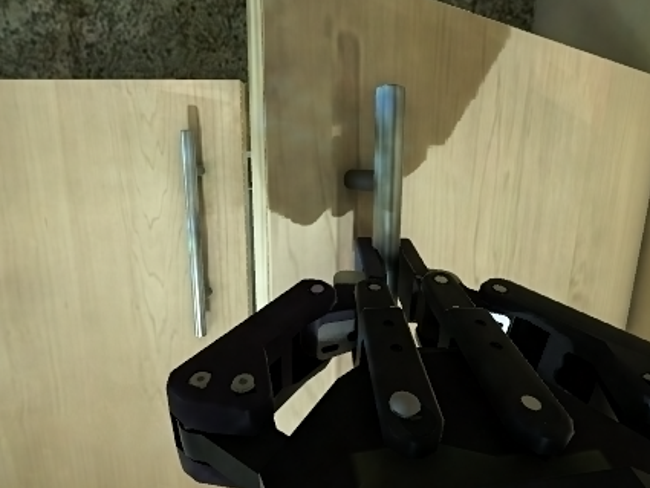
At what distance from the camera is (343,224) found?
177mm

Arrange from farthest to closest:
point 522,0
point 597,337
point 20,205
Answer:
point 522,0
point 20,205
point 597,337

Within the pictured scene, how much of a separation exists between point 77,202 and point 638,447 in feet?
1.502

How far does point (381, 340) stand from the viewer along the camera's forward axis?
8.9cm

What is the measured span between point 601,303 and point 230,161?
1.270 feet

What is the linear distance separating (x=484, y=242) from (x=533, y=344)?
0.409ft

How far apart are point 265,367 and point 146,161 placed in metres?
0.352

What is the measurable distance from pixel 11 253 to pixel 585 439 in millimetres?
513

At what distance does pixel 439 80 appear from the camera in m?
0.192

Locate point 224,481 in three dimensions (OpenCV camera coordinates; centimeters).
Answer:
(-2.3, 5.6, 8.6)

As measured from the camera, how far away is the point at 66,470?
45.7cm

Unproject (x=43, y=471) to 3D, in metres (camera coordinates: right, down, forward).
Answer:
(-0.348, 0.283, 0.459)

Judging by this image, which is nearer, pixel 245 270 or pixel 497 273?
pixel 497 273

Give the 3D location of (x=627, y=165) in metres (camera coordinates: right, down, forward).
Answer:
(0.271, -0.069, 0.322)

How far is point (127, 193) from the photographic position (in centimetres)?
38.2

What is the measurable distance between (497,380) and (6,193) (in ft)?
1.610

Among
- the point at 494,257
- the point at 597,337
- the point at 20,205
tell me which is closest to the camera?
the point at 597,337

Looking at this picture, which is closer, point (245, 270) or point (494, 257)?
point (494, 257)

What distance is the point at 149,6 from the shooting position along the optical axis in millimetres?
616

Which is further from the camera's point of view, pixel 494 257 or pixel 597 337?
pixel 494 257

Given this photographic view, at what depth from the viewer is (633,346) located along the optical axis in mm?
94

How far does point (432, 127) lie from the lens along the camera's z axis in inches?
7.67

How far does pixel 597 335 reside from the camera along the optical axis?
0.099 metres
